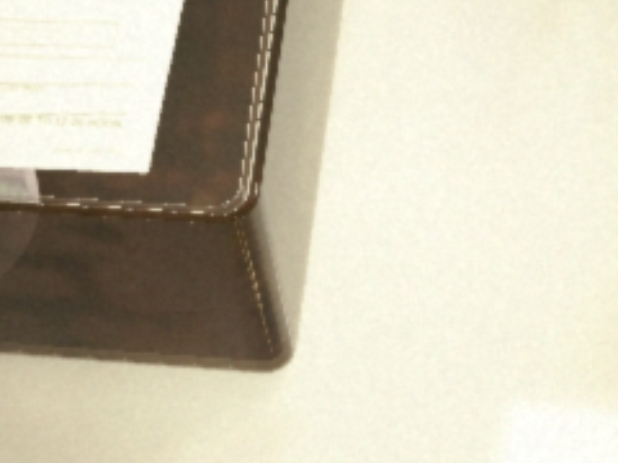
**how far away is the spot at (292, 366) from the camera in this shot
(in centimetres)**
That's 80.7 cm.

**how far away is the spot at (70, 384) from the camera in this shot
(in centimetres)**
That's 81.3 cm.

**how far away is the spot at (601, 150) from the camera in this shot
(in centimetres)**
That's 82.4 cm.

